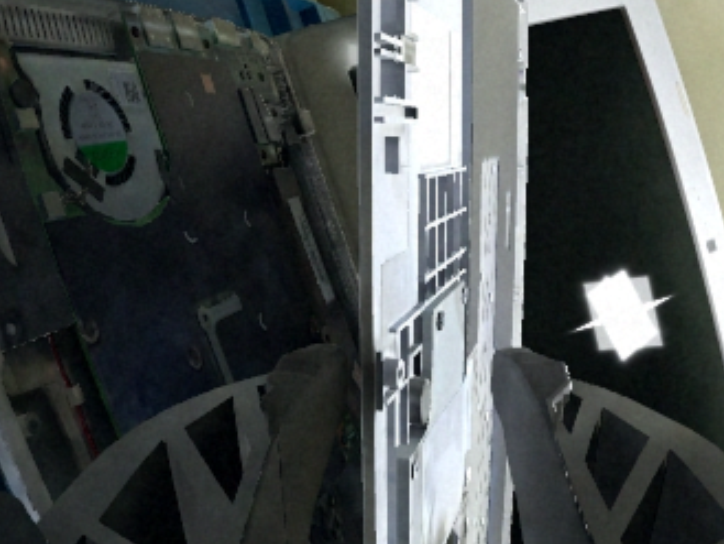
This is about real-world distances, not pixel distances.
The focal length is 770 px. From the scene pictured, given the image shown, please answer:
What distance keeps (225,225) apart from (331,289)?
65 millimetres

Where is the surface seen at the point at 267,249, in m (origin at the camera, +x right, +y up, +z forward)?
(-0.032, 0.007, 0.254)

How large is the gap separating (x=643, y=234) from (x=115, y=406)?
0.899 feet

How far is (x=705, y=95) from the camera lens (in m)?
0.396

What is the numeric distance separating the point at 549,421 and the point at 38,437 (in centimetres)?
11.3

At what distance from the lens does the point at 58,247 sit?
163mm

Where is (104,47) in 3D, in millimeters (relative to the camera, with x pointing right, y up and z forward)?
(-76, 67, 211)

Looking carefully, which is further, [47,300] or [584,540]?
[47,300]

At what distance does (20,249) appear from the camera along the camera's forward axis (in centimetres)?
15.1

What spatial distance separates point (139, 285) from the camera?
7.33 inches

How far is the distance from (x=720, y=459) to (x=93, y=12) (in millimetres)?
204

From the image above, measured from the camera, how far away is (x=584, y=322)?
346mm

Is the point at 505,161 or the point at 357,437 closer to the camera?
the point at 505,161

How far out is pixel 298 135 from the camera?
302 mm

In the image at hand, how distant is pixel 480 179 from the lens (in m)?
0.193

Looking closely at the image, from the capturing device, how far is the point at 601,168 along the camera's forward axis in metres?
0.349

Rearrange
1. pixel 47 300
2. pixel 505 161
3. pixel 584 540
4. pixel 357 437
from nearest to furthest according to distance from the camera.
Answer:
pixel 584 540
pixel 47 300
pixel 505 161
pixel 357 437

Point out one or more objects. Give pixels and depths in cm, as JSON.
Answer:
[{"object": "laptop cover panel", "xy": [428, 527], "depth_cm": 14.6}]
